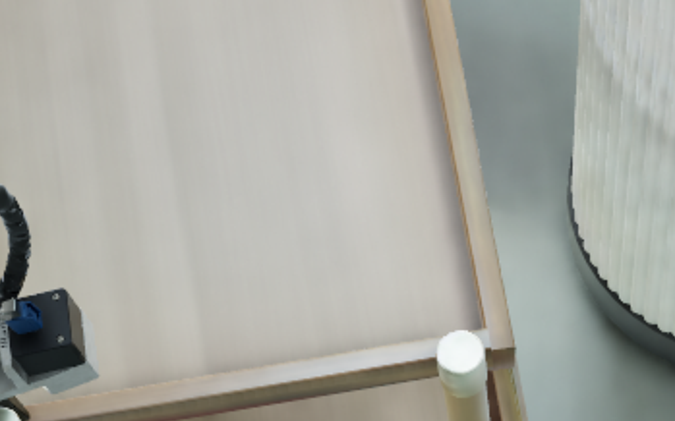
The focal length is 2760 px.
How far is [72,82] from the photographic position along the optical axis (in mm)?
1502

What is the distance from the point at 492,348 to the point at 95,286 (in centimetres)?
21.3

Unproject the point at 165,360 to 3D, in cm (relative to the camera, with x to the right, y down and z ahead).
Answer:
(-8.9, 7.7, 141.9)

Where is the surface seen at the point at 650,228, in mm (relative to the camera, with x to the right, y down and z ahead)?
(224, 13, 1976)

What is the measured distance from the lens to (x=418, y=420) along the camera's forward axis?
163.5 centimetres

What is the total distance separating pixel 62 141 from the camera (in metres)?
1.49

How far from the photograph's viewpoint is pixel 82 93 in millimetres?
1498

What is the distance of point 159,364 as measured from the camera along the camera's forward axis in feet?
4.66

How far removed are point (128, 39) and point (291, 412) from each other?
266 mm

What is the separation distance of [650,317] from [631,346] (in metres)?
0.06

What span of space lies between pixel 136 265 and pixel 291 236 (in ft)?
0.27

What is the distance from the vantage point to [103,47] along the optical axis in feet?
4.96

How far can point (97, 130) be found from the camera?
4.878 feet

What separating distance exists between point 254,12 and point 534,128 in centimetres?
75.3

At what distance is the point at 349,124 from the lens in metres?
1.47

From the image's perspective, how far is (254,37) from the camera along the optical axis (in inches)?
59.22

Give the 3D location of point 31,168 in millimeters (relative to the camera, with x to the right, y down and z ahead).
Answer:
(-164, -22, 1480)
